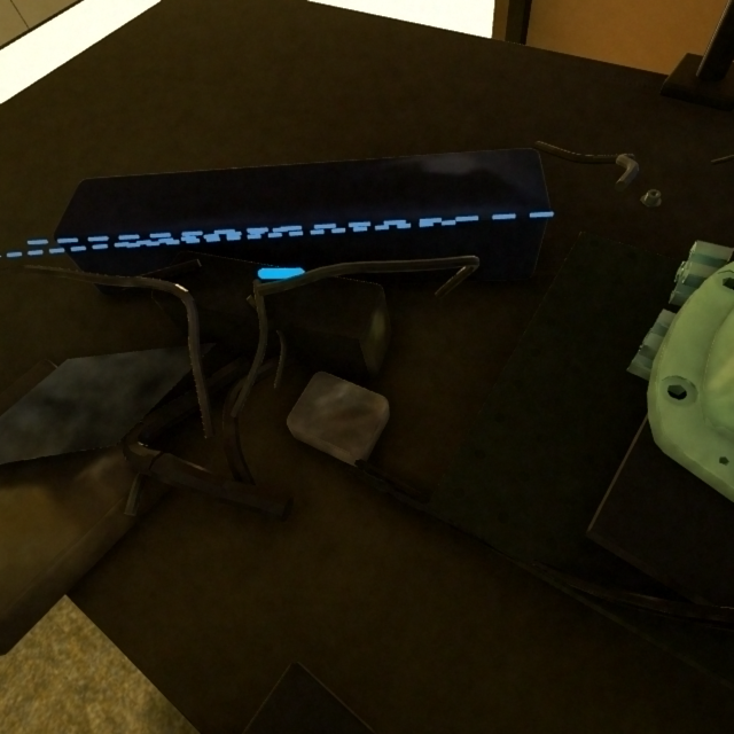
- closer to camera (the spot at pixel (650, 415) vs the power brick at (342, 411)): the spot at pixel (650, 415)
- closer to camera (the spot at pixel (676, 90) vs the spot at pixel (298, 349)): the spot at pixel (298, 349)
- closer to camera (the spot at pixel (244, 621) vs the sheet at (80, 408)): the spot at pixel (244, 621)
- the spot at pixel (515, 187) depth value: 31.2 centimetres
